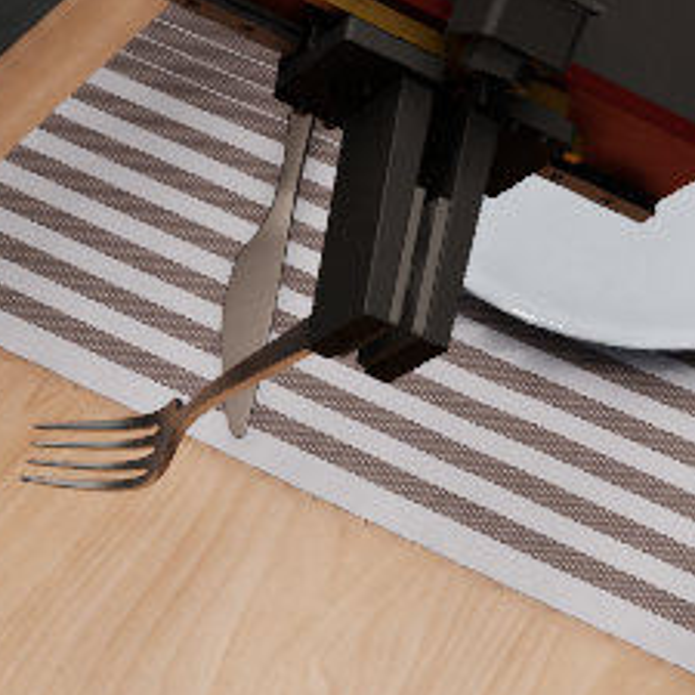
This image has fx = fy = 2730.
The camera depth at the surface at (236, 270) is 1027mm.
The table knife at (242, 298) sits 1017mm from the camera.
The vector from the fork at (183, 415) to the table knife at (242, 298) has a length of 287mm.
Between the surface at (455, 347) and the surface at (603, 396), the distance is 59mm.
Relative to the camera, the fork at (183, 415) sits at a depth of 732mm.
From the viewpoint of this photo, the surface at (409, 381) is 992mm away.
From the lens, the surface at (480, 483) is about 957mm away.
